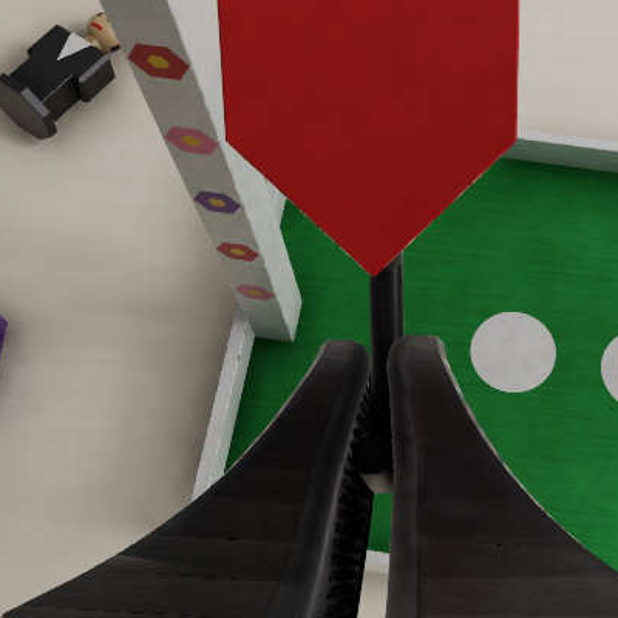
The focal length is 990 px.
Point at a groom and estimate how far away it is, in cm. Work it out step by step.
Pixel: (53, 68)
Opposite edges: (36, 41), (87, 102)
Size in the image = √((87 - 36)² + (102 - 41)²) = 80 px
Real size ≈ 3.0 cm
Depth = focal length × real size / size in the image = 990 × 3.0 / 80 = 37.1 cm
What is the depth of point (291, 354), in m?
0.348
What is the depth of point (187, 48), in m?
0.194
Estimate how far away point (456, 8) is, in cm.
10.7
